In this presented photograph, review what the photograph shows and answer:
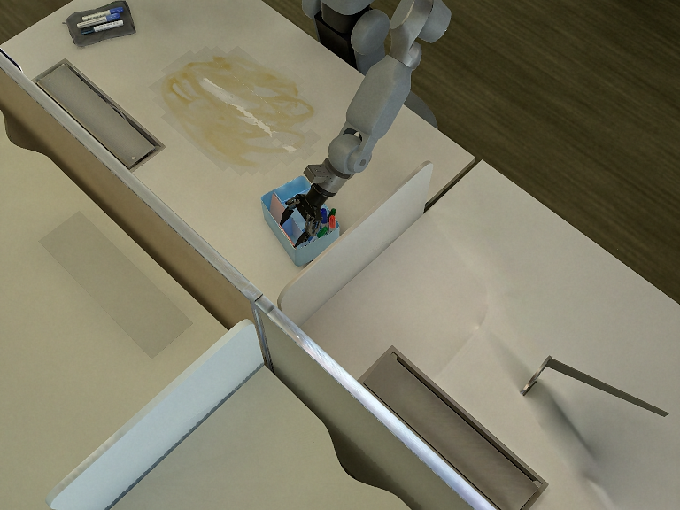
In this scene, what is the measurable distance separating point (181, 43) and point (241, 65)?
219 mm

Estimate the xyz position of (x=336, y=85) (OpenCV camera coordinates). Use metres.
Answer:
(-0.012, -0.531, 2.311)

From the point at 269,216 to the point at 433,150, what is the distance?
21.61 inches

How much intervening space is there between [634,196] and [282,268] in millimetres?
1766

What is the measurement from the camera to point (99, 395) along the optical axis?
6.069 ft

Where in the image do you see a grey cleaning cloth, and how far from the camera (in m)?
(71, 21), 2.424 m

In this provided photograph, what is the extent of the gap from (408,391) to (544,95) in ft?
6.54

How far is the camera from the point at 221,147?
86.49 inches

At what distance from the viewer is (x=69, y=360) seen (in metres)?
1.89

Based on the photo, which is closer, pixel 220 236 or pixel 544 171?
pixel 220 236

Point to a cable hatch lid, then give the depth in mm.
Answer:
(123,132), 2219 mm

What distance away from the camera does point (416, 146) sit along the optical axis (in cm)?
220.0

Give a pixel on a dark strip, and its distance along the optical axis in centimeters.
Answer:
(576,374), 165.2 centimeters

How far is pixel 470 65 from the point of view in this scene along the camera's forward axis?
3.40 metres

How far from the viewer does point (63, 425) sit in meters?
1.81

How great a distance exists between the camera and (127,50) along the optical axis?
7.797ft

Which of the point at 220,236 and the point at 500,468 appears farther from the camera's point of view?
the point at 220,236

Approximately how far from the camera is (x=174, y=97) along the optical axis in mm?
2285

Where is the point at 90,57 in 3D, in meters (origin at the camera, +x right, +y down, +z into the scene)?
(-0.799, -0.631, 2.362)

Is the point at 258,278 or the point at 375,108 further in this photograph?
the point at 258,278
